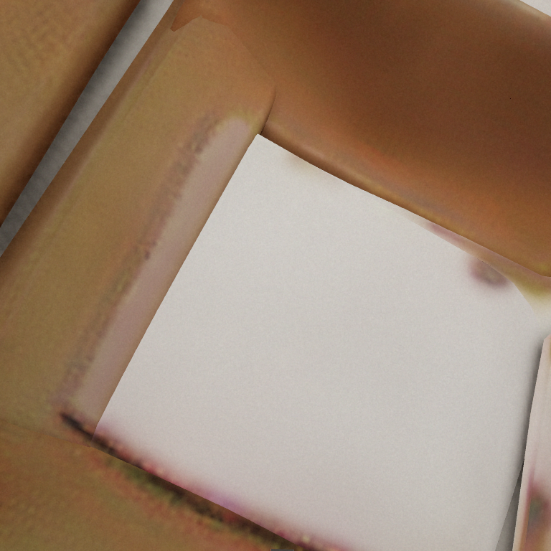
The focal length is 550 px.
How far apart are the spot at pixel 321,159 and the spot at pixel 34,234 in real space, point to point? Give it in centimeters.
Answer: Approximately 18.0 centimetres
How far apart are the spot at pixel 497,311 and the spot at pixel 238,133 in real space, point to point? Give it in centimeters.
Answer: Approximately 19.4 centimetres
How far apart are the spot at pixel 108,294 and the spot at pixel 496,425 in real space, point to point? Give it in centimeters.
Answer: Approximately 23.1 centimetres
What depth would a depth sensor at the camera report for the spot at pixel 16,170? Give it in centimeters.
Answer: Approximately 28.1 centimetres
